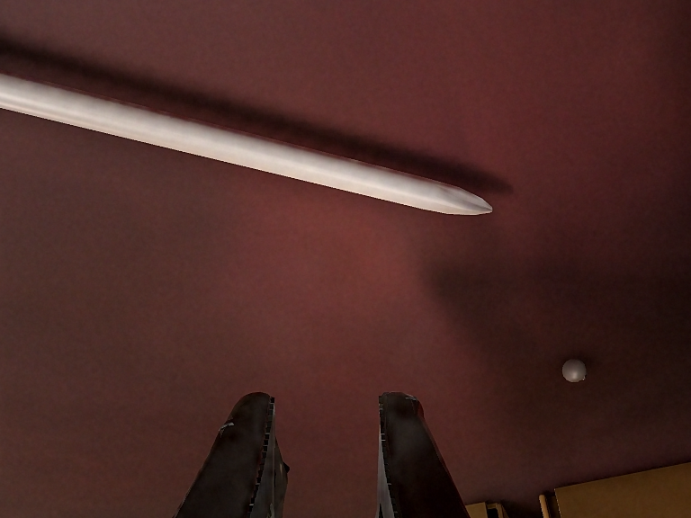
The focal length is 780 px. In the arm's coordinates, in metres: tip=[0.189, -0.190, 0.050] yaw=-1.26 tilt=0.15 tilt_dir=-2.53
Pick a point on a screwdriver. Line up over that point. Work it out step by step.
Screwdriver: pixel (51, 99)
Where the gripper would land: (320, 199)
Error right in the picture ≈ -0.036 m
Error up in the picture ≈ 0.032 m
Picture right, in the arm's axes = (cos(yaw), sin(yaw)) = (cos(-1.26), sin(-1.26)) = (0.306, -0.952)
Picture up, in the arm's axes = (-sin(yaw), cos(yaw)) = (0.952, 0.306)
Move = error right × picture right + error up × picture up = -0.036 × (0.306, -0.952) + 0.032 × (0.952, 0.306) = (0.019, 0.044) m
New position = tip + move = (0.189, -0.190) + (0.019, 0.044) = (0.208, -0.146) m
Length of the move = √(0.019² + 0.044²) = 0.048 m
Lined up to begin with (within 0.02 m)? 0.048 ≥ 0.02, so no
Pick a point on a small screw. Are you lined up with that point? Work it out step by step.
Small screw: pixel (577, 372)
Where the gripper would land: (320, 199)
Error right in the picture ≈ 0.058 m
Error up in the picture ≈ -0.053 m
Picture right, in the arm's axes = (cos(yaw), sin(yaw)) = (cos(-1.26), sin(-1.26)) = (0.306, -0.952)
Picture up, in the arm's axes = (-sin(yaw), cos(yaw)) = (0.952, 0.306)
Move = error right × picture right + error up × picture up = 0.058 × (0.306, -0.952) + (-0.053) × (0.952, 0.306) = (-0.033, -0.071) m
New position = tip + move = (0.189, -0.190) + (-0.033, -0.071) = (0.156, -0.261) m
Length of the move = √((-0.033)² + (-0.071)²) = 0.078 m
Lined up (within 0.02 m)? 0.078 ≥ 0.02, so no
